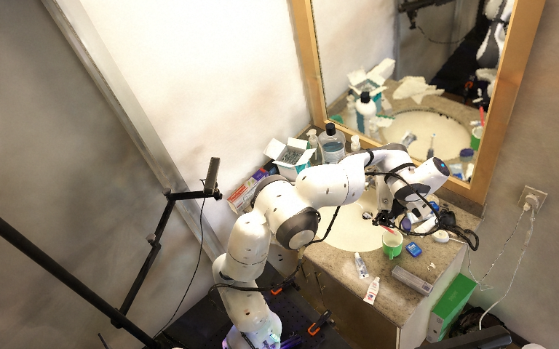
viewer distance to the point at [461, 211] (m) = 1.6
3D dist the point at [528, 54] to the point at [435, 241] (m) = 0.8
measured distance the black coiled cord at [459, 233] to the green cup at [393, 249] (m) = 0.3
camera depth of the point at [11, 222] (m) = 1.3
